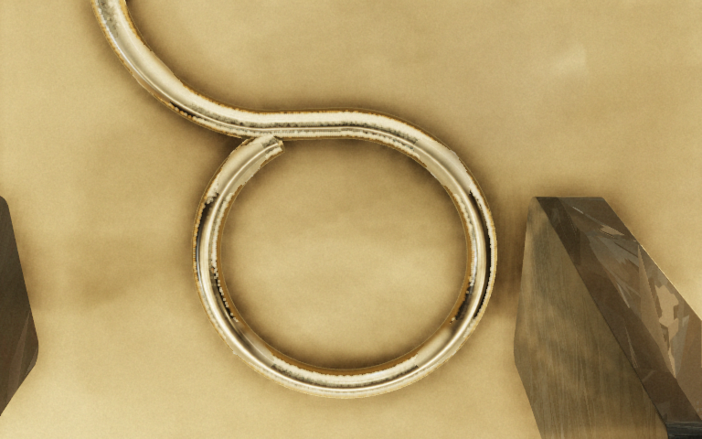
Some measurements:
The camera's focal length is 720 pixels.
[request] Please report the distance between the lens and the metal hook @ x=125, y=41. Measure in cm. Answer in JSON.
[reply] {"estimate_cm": 7.7}
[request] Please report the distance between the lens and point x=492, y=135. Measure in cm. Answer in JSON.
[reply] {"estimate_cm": 8.3}
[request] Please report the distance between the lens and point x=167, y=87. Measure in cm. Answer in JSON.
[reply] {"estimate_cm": 7.9}
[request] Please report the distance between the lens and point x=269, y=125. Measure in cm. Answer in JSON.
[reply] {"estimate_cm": 7.9}
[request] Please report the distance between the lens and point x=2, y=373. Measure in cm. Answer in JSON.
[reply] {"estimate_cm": 7.6}
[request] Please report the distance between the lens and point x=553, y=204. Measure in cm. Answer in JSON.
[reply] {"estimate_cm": 7.3}
